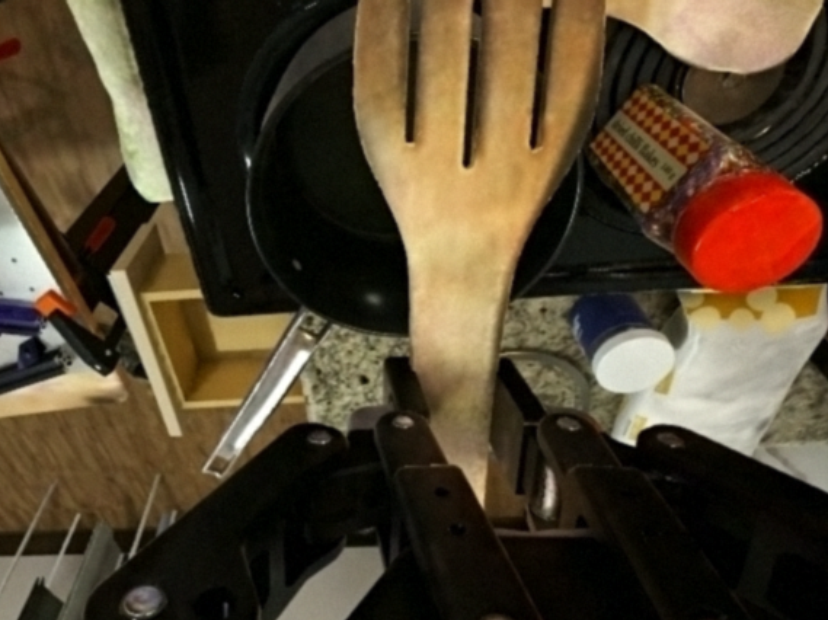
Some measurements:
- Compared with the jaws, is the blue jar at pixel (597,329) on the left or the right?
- right
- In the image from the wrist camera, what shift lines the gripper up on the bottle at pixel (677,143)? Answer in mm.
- right by 154 mm; up by 63 mm
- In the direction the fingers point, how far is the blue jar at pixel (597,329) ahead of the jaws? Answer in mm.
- roughly 314 mm
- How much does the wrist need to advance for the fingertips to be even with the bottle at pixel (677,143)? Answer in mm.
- roughly 165 mm
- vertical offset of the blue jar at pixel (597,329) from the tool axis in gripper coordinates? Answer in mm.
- down by 101 mm
